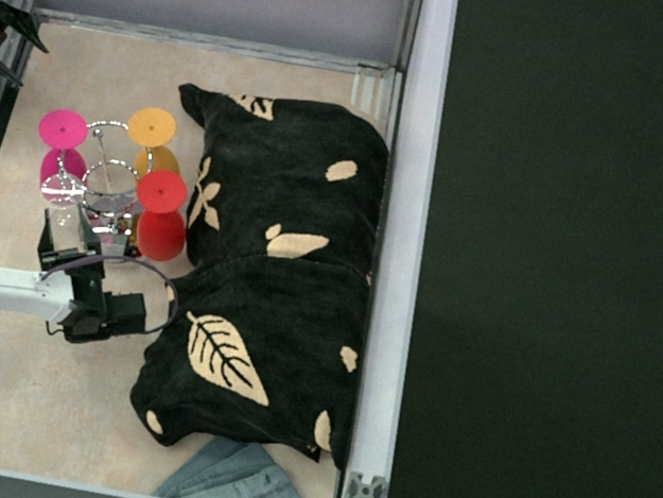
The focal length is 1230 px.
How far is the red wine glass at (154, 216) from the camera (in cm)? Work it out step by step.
Real size ≈ 6.7 cm
Edge pixels: (140, 216), (181, 216)
Apparent size = 181 − 140 = 41 px
Distance from the camera = focal length × real size ÷ apparent size = 1230 × 6.7 ÷ 41 = 201.0 cm
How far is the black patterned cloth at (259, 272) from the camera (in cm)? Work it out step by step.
Real size ≈ 58.9 cm
Edge pixels: (236, 441), (284, 98)
Apparent size = √((284 − 236)² + (441 − 98)²) = 346 px
Distance from the camera = focal length × real size ÷ apparent size = 1230 × 58.9 ÷ 346 = 209.4 cm
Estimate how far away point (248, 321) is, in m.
1.919
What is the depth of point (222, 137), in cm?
207.4
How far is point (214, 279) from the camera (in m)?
1.958
